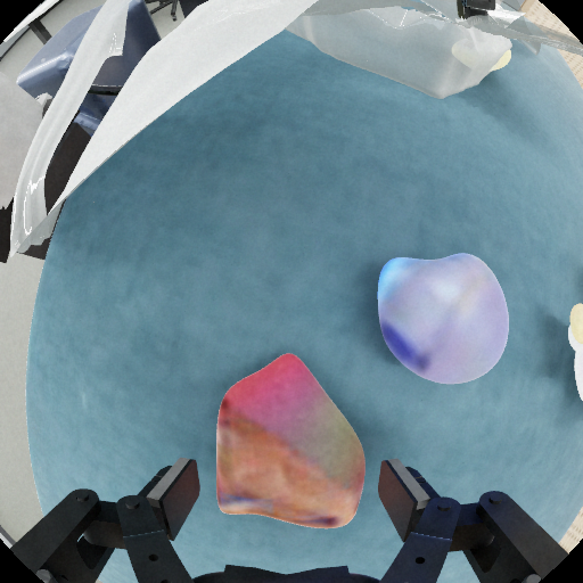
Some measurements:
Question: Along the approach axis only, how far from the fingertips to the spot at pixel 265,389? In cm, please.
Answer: 0.6 cm

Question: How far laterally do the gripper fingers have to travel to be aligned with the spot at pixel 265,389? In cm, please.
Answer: 1.0 cm left

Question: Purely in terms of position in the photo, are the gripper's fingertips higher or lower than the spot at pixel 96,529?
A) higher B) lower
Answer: A

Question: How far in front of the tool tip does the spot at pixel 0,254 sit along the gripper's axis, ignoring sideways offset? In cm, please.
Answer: 2.0 cm

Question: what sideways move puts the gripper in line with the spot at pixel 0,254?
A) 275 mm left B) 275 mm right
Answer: A

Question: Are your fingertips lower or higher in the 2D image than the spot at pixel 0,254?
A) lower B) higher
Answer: A

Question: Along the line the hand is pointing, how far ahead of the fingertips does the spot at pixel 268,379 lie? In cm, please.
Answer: 0.9 cm

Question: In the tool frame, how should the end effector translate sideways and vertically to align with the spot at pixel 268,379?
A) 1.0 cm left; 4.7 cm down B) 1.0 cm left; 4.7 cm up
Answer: B

